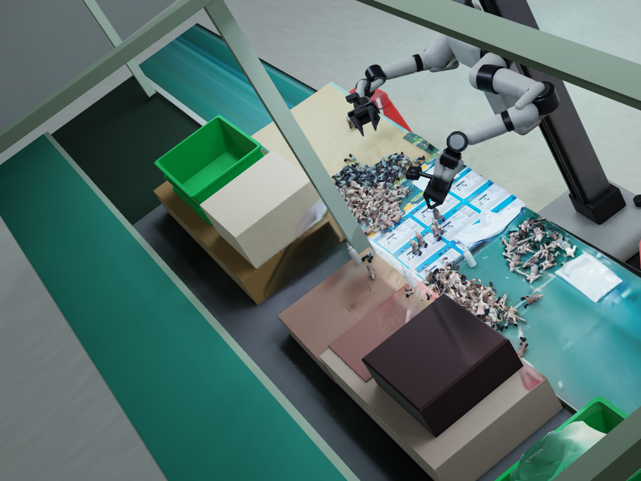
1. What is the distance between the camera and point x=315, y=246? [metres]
about 4.13 metres
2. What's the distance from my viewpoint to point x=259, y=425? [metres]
about 3.59 metres
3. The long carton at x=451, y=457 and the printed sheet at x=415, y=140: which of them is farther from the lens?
the printed sheet
